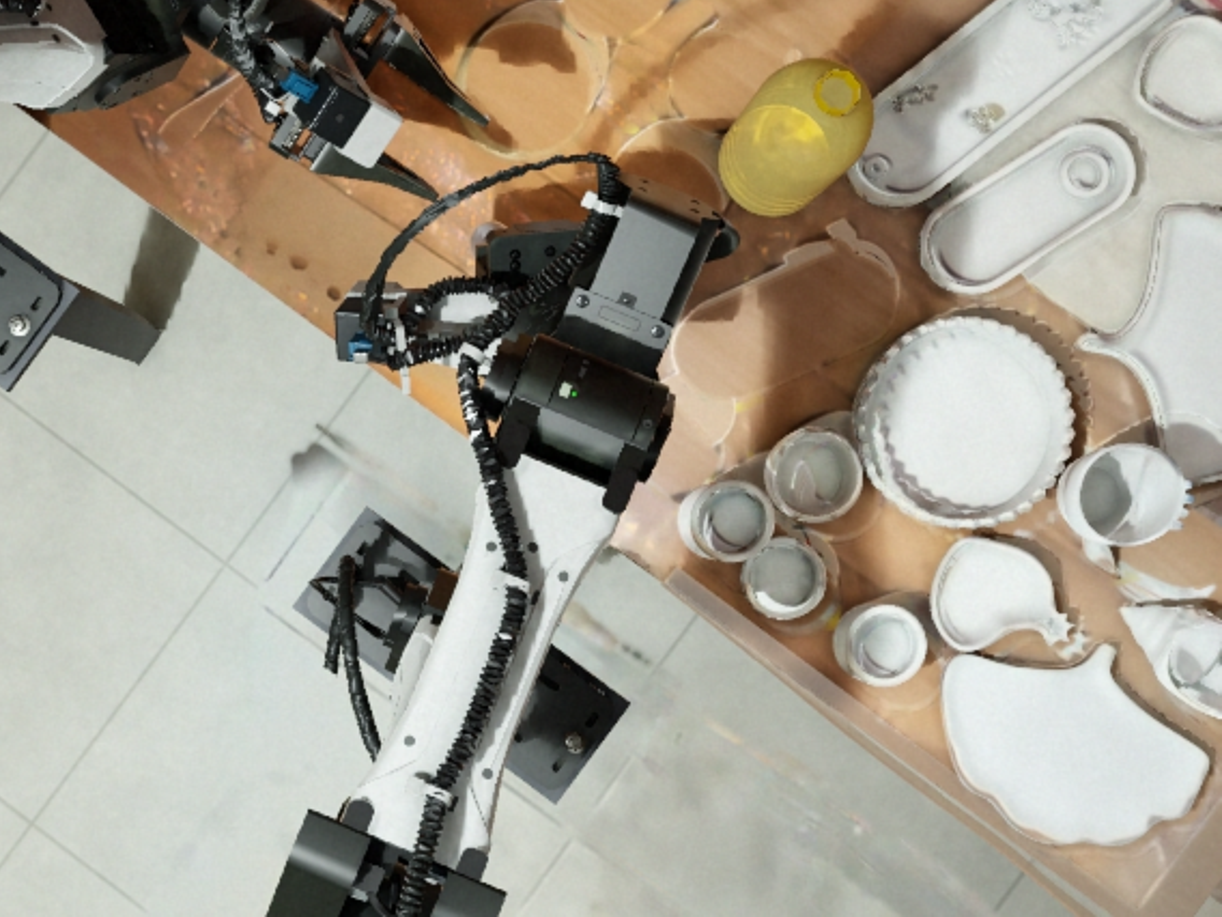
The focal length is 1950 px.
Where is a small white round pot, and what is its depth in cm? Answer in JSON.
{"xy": [810, 468], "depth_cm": 123.6}
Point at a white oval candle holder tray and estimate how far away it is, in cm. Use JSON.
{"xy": [1046, 199], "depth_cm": 122.9}
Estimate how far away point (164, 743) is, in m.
2.070
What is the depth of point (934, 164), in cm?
123.3
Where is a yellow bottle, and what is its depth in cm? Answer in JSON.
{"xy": [810, 136], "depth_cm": 104.3}
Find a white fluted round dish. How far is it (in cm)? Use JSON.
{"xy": [956, 438], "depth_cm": 123.1}
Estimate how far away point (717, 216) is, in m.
0.931
